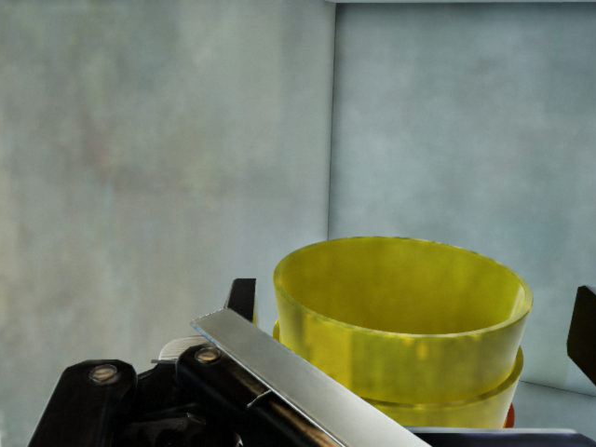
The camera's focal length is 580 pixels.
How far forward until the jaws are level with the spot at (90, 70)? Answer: 16 millimeters
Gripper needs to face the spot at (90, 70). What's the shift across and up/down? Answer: left by 92 millimeters, up by 63 millimeters
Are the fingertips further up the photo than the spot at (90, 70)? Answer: no
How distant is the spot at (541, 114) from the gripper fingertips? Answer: 211 millimeters
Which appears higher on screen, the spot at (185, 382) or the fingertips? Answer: the fingertips
